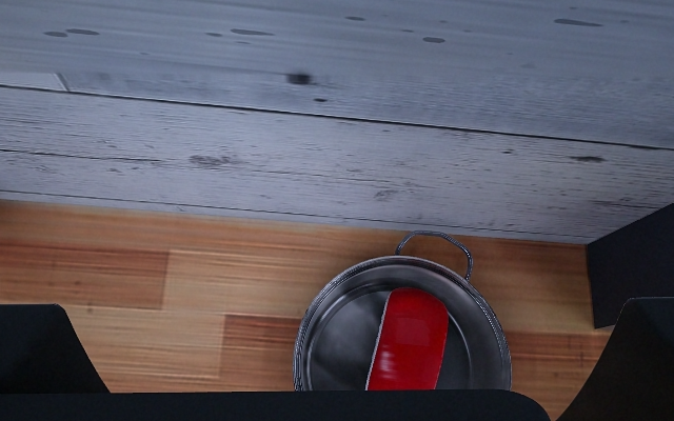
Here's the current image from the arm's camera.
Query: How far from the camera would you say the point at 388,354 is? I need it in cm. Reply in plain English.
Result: About 25.7 centimeters from the camera.
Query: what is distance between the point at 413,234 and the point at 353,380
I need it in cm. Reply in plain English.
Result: They're about 7.7 centimeters apart.
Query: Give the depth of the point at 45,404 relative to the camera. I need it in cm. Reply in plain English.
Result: Roughly 3.9 centimeters from the viewpoint.
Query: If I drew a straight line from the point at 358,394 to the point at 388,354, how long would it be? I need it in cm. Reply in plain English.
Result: Around 22.5 centimeters.
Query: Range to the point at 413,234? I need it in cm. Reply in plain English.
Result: Around 27.9 centimeters.
